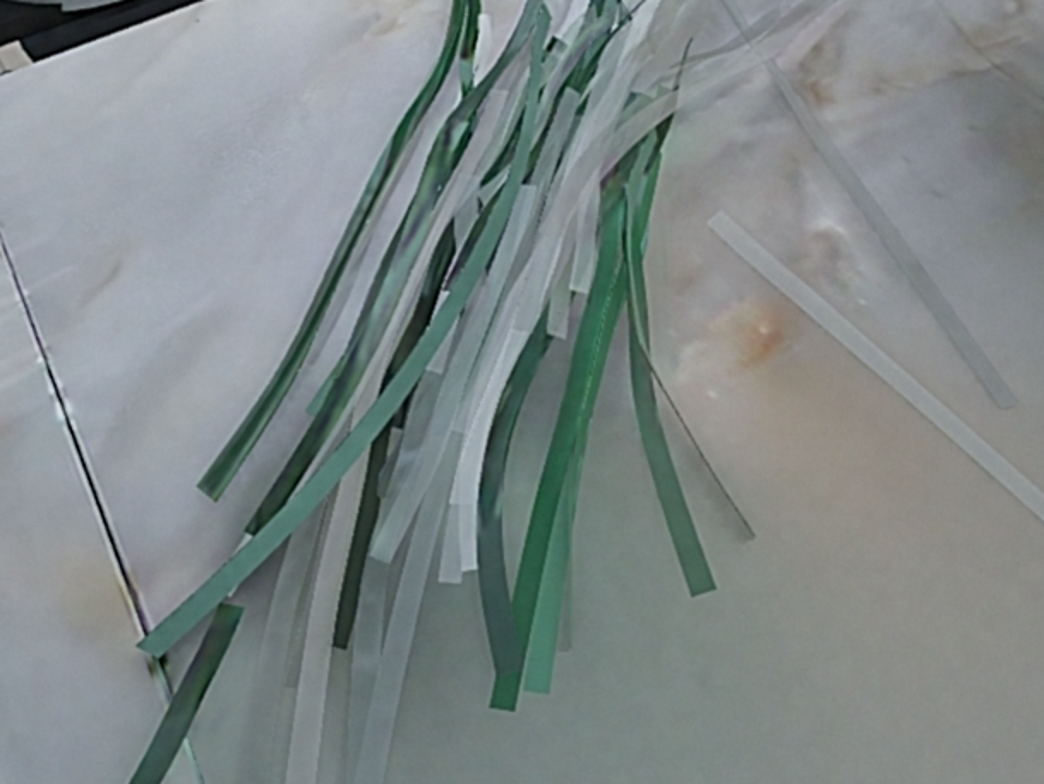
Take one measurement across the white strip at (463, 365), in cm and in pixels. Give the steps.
Real size ≈ 17.5 cm
Opposite edges: (394, 555), (529, 185)
Size in the image = √((529 − 394)² + (555 − 185)²) = 394 px
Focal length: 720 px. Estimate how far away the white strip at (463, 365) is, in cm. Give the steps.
Distance = focal length × real size / size in the image = 720 × 17.5 / 394 = 32.0 cm
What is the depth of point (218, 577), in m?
0.248
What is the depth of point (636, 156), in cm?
37.7
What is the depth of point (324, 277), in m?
0.332
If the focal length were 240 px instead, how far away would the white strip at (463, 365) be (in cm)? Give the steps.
Distance = focal length × real size / size in the image = 240 × 17.5 / 394 = 10.7 cm
